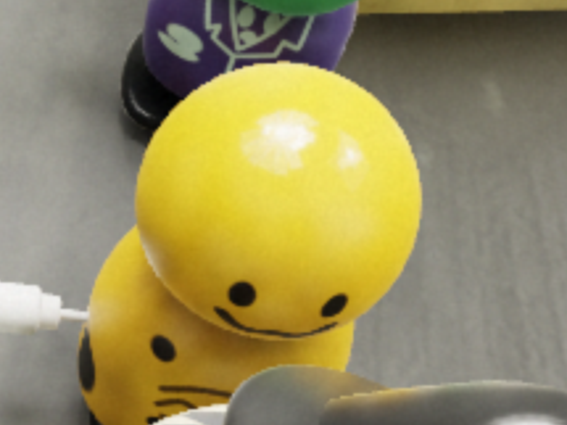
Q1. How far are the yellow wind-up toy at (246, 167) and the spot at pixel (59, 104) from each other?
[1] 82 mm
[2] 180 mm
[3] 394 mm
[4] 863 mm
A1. 1

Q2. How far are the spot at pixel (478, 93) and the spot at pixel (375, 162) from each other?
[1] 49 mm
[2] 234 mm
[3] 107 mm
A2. 3

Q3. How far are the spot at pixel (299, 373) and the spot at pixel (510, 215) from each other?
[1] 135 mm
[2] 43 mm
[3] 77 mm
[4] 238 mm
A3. 1

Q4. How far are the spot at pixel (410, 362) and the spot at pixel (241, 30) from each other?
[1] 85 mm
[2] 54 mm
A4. 2

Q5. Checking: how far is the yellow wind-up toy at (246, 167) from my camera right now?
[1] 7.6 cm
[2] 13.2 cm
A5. 2

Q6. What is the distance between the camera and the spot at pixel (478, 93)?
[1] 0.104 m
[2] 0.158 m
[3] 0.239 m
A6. 3

